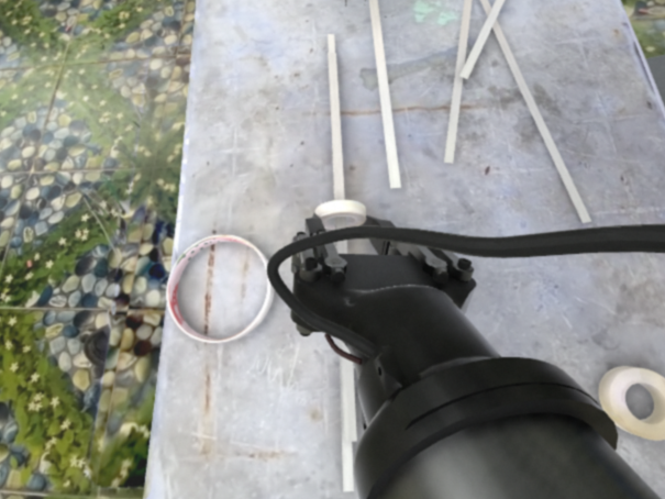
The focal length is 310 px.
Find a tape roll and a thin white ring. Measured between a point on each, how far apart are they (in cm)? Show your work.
Tape roll: pixel (618, 410), depth ≈ 20.4 cm
Thin white ring: pixel (177, 315), depth ≈ 25.6 cm
Offset in the image plane ≈ 31.4 cm
Depth offset = 25.6 − 20.4 = 5.2 cm
Distance = √(offset in the image plane² + depth offset²) = √(31.4² + 5.2²) = 31.8 cm
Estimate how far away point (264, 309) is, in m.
0.245
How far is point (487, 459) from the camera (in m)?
0.063
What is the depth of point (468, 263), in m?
0.153
